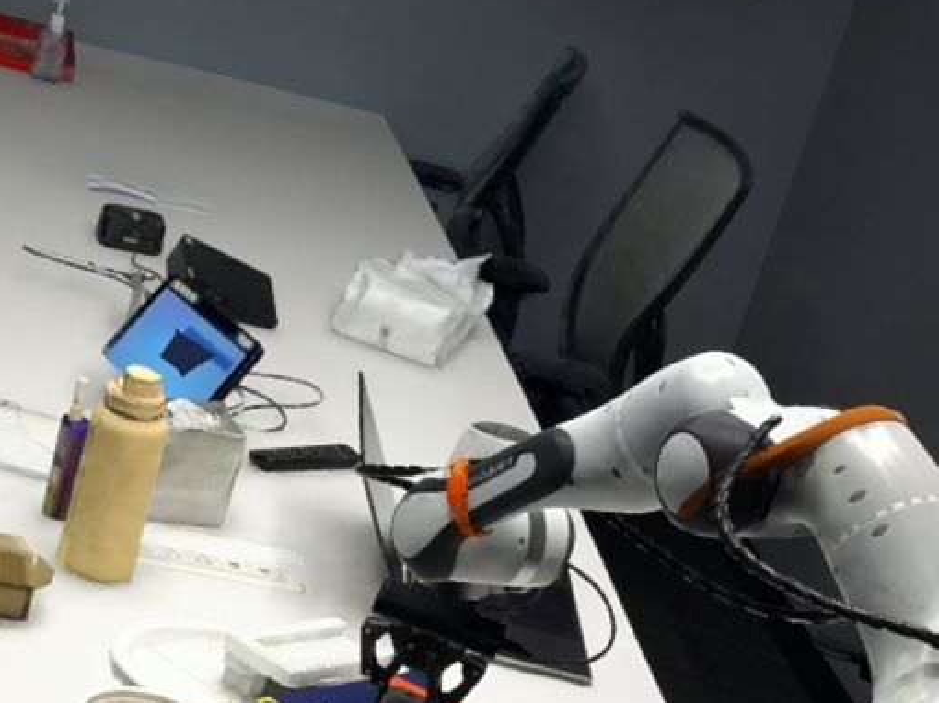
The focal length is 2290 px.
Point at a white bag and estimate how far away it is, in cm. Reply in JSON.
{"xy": [444, 302], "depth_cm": 376.7}
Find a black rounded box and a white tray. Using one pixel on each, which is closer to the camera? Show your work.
Black rounded box: pixel (127, 234), depth ≈ 388.0 cm
White tray: pixel (315, 652), depth ≈ 261.4 cm
Depths: 261.4 < 388.0
Closer to the camera: white tray
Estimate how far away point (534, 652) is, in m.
2.803
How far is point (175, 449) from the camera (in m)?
2.867
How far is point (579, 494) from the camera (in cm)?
206.5
